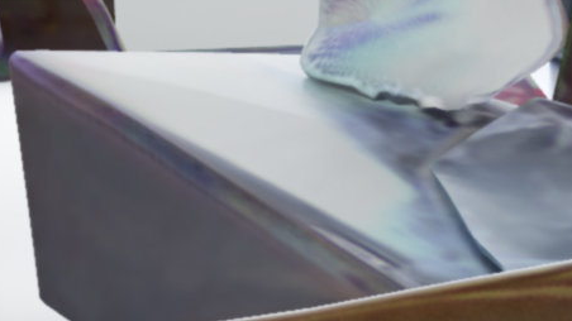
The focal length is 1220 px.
Looking at the spot at pixel (146, 154) and the spot at pixel (520, 316), what sits nearer the lens is the spot at pixel (520, 316).
The spot at pixel (325, 156) and the spot at pixel (51, 97) sit about 21.2 cm from each other.
Along the camera's viewing axis, the spot at pixel (313, 295) is 68.0 cm out.
The spot at pixel (325, 156) sits 78.9 cm from the camera.
The spot at pixel (491, 77) and the spot at pixel (520, 316) are 33.5 cm apart.
Of the spot at pixel (341, 212) and the spot at pixel (491, 77), the one nearer the lens is the spot at pixel (341, 212).
